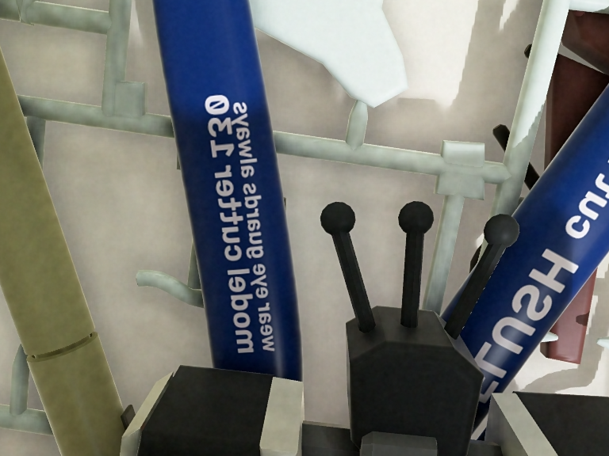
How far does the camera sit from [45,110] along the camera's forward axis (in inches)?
3.31

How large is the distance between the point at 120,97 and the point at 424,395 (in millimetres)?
58

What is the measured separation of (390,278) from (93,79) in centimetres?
5.9

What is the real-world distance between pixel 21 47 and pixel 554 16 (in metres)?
0.081

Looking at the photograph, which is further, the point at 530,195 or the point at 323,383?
the point at 323,383

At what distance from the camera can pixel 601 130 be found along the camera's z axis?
73mm

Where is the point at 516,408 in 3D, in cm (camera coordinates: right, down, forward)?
(2.6, 2.2, 7.2)

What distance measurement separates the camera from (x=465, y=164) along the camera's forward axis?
3.26 inches

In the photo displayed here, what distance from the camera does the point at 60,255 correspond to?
0.264 ft

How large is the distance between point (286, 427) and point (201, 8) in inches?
2.00

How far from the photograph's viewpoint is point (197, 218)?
0.078m

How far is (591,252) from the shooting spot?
0.076 meters

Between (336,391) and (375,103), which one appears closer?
(375,103)

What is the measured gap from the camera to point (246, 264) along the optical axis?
78 millimetres

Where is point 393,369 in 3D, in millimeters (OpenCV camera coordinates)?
(9, 15, 61)

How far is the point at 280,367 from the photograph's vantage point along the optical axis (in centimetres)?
8.1

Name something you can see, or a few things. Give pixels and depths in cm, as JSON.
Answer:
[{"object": "olive pen", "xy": [57, 318], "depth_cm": 7.9}, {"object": "white parts runner", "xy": [334, 34], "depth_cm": 8.0}]
